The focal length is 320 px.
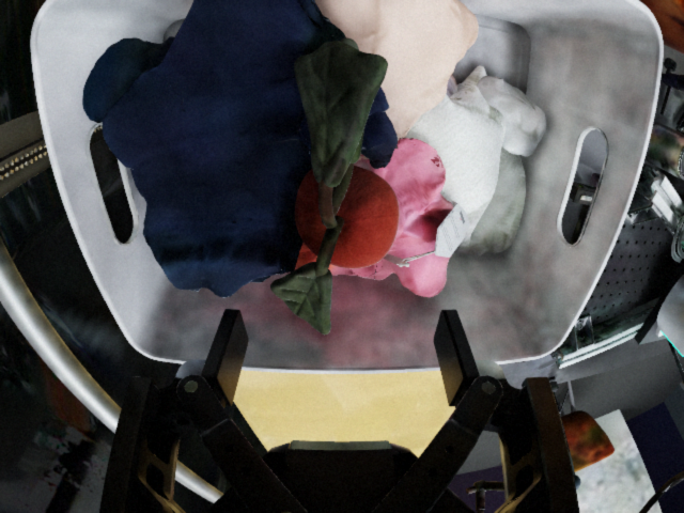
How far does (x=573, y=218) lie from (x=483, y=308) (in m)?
0.18

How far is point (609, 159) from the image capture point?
163 millimetres

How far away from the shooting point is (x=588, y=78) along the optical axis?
0.17m

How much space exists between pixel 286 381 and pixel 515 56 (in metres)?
0.57

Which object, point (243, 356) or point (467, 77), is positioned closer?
point (243, 356)

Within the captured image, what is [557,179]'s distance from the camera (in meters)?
0.23

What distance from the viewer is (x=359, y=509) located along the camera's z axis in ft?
0.21

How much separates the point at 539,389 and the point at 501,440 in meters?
0.03

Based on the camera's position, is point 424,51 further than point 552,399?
Yes

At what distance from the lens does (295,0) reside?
14.8 cm

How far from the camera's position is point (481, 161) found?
0.23 m

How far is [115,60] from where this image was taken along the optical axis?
0.17 m

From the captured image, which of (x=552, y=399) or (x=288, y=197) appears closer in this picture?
(x=552, y=399)

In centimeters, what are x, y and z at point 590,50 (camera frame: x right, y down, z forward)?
(19.1, -15.8, 15.3)

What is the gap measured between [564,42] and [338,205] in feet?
0.80

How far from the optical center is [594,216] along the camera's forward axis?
187 millimetres

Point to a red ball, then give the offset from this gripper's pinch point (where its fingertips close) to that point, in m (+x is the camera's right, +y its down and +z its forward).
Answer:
[336, 205], offset (-0.003, -0.055, 0.047)

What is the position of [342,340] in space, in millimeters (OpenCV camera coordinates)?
(0, 71, 261)
